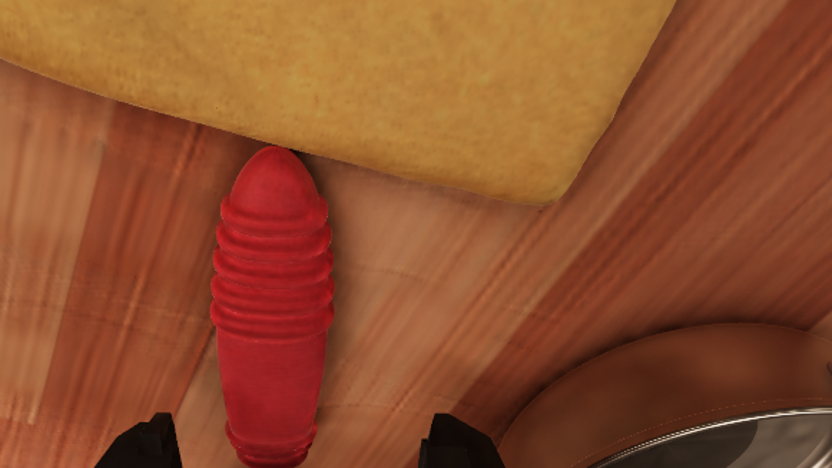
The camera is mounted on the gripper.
What distance along the pointing axis separates the jaws from the spoon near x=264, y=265?
A. 3.5cm B. 6.9cm C. 13.5cm D. 1.8cm
D
Is the pointing axis of your fingers within 5cm of pixel x=748, y=231?
A. Yes B. No
B
Compare pixel x=453, y=378 and pixel x=3, y=342: which is nearer the fingertips?
A. pixel x=3, y=342 B. pixel x=453, y=378
B
Check whether the end effector's approach axis comes within 1.8cm of the spoon.
A. Yes B. No
B
